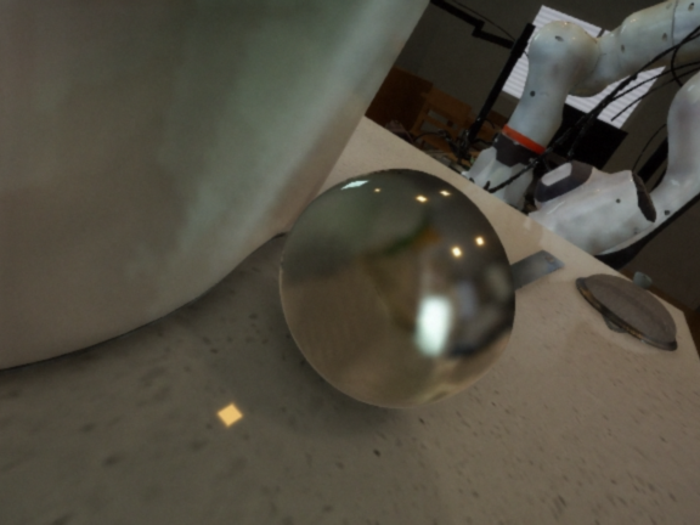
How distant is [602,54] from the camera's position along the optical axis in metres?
0.779

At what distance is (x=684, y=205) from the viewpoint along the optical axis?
51.9 cm

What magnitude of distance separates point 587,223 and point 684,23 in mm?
496

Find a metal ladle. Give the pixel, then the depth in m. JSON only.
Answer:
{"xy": [400, 299], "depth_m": 0.079}

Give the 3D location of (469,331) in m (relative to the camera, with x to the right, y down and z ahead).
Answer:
(0.026, 0.015, 0.081)

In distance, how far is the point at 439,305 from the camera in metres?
0.078

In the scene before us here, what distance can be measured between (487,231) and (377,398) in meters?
0.048

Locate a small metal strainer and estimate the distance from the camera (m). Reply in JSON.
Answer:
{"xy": [608, 298], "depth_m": 0.257}

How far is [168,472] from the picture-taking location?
0.083m

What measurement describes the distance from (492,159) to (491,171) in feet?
0.097

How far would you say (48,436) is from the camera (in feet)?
0.266

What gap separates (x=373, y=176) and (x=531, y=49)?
34.96 inches

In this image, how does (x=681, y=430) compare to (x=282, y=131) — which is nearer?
(x=282, y=131)

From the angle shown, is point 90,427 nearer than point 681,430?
Yes

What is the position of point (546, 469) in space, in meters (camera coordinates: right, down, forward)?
(0.065, 0.069, 0.122)

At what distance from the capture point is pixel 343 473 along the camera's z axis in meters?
0.097

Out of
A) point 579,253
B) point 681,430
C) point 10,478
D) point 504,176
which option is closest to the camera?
point 10,478

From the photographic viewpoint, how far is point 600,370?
0.191m

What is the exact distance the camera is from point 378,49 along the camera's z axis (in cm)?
11.2
